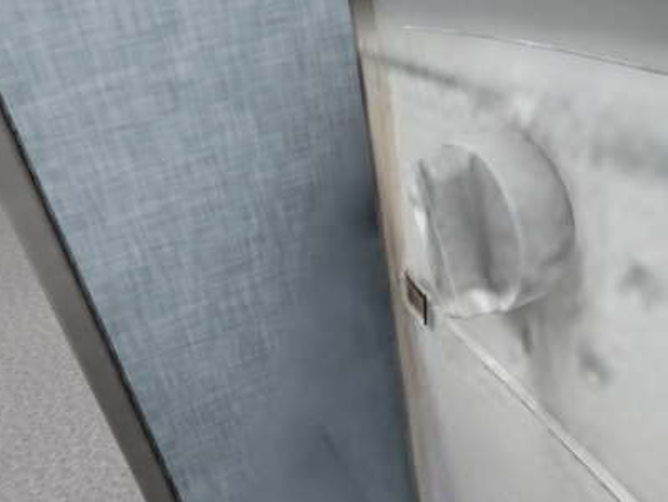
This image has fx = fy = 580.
Question: Looking at this photo, is the spot at pixel (125, 59) farther from the camera than the oven knob located at (467, 209)? (yes/no)
Answer: Yes

Question: Is the spot at pixel (420, 436) nearer than 20cm to the camera or not? (yes/no)
Answer: No

Question: please estimate depth for the spot at pixel (578, 125)
Answer in cm.
Answer: About 11.4cm

Question: Estimate the distance from the camera to the spot at pixel (154, 451). Answer in cm.
Answer: About 35.8cm

Question: Which is at a greater distance from the camera, the spot at pixel (22, 299) or the spot at pixel (495, 457)?
Answer: The spot at pixel (22, 299)

